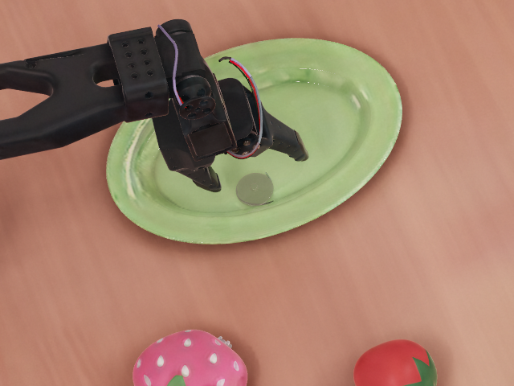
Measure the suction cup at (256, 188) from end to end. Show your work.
Physical size ≈ 2.7 cm
Opposite edges: (236, 190), (273, 188)
Size in the image = √((273 - 236)² + (190 - 188)²) = 37 px
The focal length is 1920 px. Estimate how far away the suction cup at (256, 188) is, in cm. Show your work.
Depth = focal length × physical size / size in the image = 1920 × 2.7 / 37 = 140.1 cm
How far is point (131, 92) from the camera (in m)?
1.197
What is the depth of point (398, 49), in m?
1.444
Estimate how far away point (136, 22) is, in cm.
148.5
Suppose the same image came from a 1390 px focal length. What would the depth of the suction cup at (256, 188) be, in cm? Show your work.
Depth = focal length × physical size / size in the image = 1390 × 2.7 / 37 = 101.4 cm
